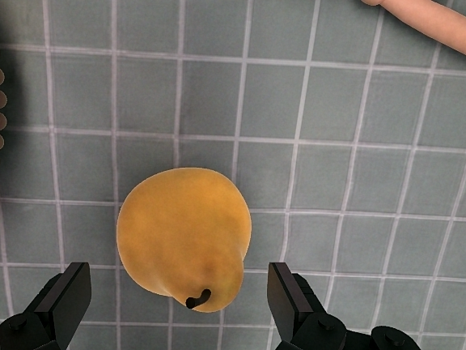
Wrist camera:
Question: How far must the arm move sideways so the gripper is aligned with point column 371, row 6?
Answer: Right 11.2 cm.

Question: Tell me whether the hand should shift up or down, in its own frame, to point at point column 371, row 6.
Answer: Up.

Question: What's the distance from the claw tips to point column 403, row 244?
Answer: 17.4 cm.

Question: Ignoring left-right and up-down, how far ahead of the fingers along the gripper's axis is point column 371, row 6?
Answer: 6.3 cm.

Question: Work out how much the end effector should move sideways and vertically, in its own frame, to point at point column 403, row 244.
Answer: Right 15.9 cm / down 1.8 cm.

